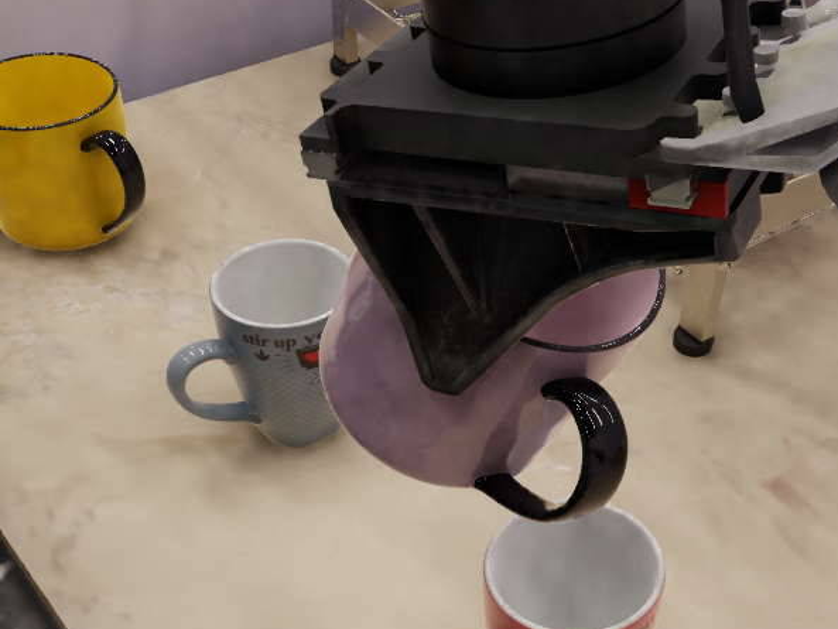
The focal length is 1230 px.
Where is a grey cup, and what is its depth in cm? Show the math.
Location: (276, 328)
Endpoints: (253, 423), (262, 241)
Size in the image = √((262 − 253)² + (423 − 241)²) = 182 px
Real size ≈ 9.0 cm
Distance = focal length × real size / size in the image = 1230 × 9.0 / 182 = 60.8 cm
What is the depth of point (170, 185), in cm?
79.4
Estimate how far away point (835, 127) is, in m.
0.229
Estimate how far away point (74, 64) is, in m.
0.734
